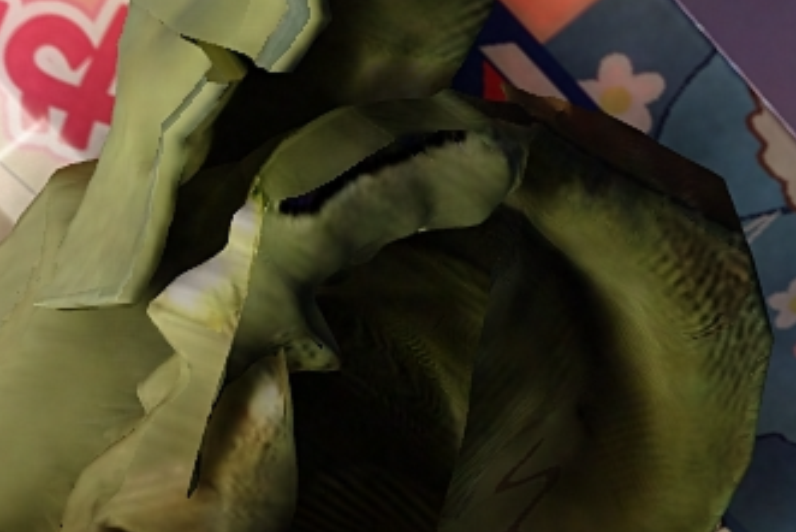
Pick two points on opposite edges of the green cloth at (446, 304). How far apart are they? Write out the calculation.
True span ≈ 9.2 cm
Edges: (111, 122), (747, 468)
Apparent span = √((747 - 111)² + (468 - 122)²) = 724 px
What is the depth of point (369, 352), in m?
0.17
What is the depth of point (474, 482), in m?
0.18
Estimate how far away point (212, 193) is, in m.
0.18
